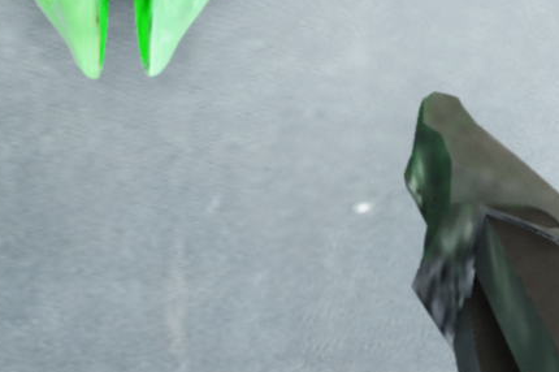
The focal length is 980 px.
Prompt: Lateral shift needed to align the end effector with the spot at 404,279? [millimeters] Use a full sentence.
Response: To line the gripper up with the spot at 404,279, it needs to move 48 mm right.

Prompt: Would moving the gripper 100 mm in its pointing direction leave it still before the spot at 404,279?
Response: No.

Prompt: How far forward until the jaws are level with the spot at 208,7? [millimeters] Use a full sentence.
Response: In the gripper's forward direction, the gap from the tips to the spot at 208,7 measures 49 mm.

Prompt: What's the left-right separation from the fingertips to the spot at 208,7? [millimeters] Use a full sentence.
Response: The left/right displacement of the spot at 208,7 relative to the tool tip is 3 mm right.

